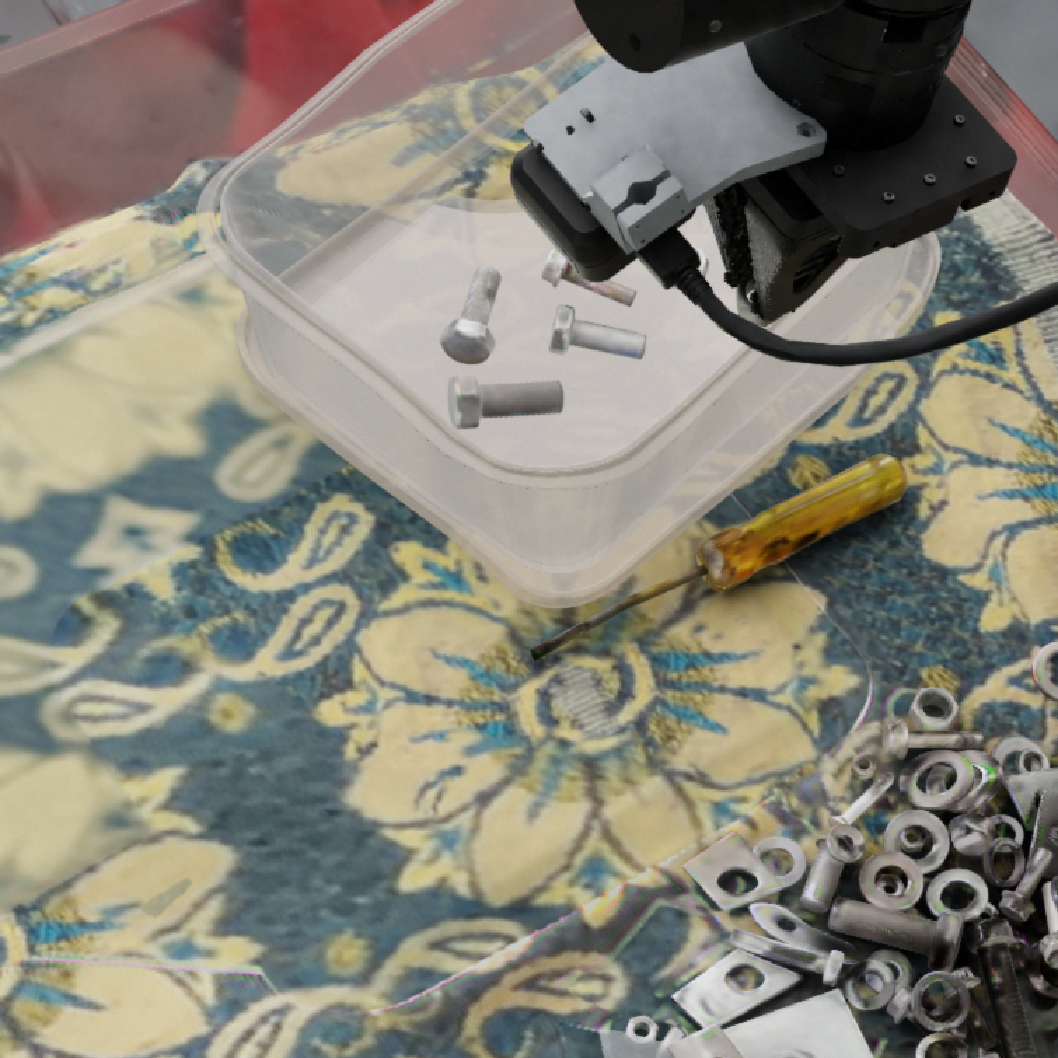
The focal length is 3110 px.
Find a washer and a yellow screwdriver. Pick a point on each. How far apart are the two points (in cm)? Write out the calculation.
Washer: at (931, 824), depth ≈ 103.1 cm
Yellow screwdriver: at (865, 495), depth ≈ 109.0 cm
Difference in the image plane ≈ 11.3 cm
Depth difference = 109.0 - 103.1 = 5.9 cm
Total distance = √(difference in the image plane² + depth difference²) = √(11.3² + 5.9²) = 12.7 cm
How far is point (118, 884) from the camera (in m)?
0.993
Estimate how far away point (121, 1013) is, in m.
0.971
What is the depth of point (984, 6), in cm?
226.8
